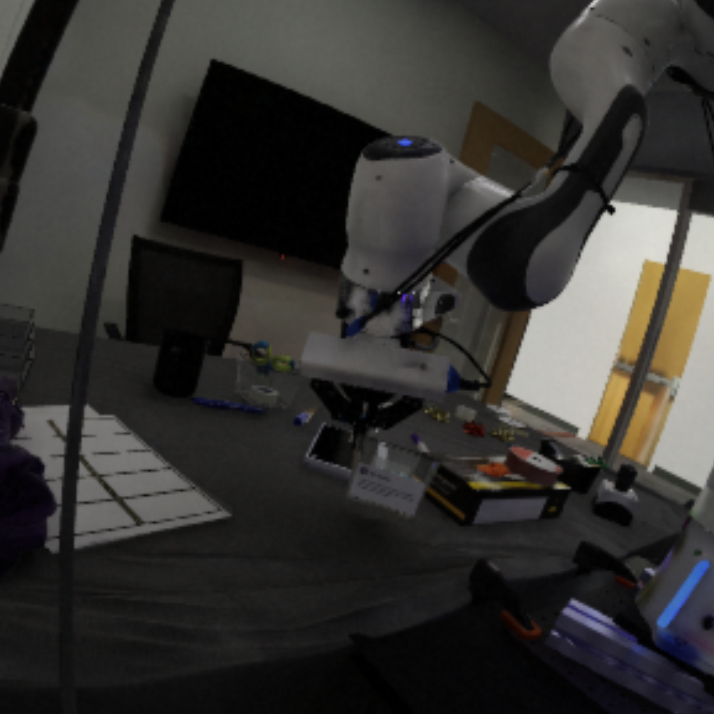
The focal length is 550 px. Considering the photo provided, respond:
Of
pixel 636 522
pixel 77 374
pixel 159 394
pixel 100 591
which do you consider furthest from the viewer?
pixel 636 522

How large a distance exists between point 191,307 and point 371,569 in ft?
5.074

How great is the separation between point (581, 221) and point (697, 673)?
0.419 m

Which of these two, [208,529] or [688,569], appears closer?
[688,569]

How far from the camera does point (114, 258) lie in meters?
2.166

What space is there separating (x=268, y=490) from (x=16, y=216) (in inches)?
75.17

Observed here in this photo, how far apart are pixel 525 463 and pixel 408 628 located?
44.4cm

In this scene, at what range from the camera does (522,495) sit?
783 millimetres

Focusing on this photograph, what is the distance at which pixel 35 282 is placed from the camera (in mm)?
2002

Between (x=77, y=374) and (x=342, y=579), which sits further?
(x=342, y=579)

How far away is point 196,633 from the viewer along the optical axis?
363 millimetres

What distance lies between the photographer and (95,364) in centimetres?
92.4

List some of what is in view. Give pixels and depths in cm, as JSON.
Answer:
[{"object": "black box", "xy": [505, 500], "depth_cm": 76.4}, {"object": "clear plastic box", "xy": [408, 470], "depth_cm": 60.5}]

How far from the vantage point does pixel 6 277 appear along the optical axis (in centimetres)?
192.3

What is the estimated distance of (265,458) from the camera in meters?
0.771

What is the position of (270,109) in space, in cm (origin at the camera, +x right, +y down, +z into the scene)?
(-36.9, -108.1, 219.9)

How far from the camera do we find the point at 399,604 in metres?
0.475

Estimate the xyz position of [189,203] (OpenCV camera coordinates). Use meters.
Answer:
(-0.703, -0.646, 2.161)
